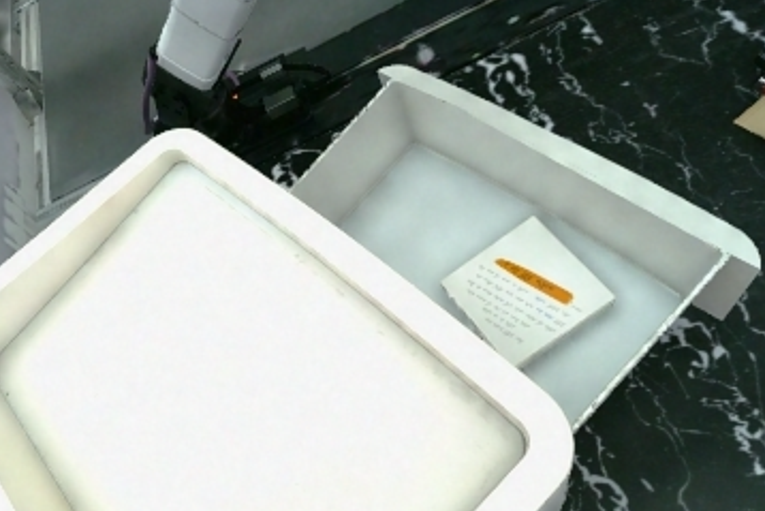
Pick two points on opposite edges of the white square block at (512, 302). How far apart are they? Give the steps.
True size ≈ 7.8 cm
Opposite edges: (476, 329), (576, 257)
Apparent size = √((576 − 476)² + (329 − 257)²) = 123 px
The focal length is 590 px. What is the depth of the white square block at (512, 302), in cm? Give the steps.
Depth = focal length × true size ÷ apparent size = 590 × 7.8 ÷ 123 = 37.4 cm
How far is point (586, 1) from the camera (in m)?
0.568
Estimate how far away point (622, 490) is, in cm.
41.2
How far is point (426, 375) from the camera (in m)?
0.244
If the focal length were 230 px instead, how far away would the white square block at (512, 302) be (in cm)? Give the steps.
Depth = focal length × true size ÷ apparent size = 230 × 7.8 ÷ 123 = 14.6 cm
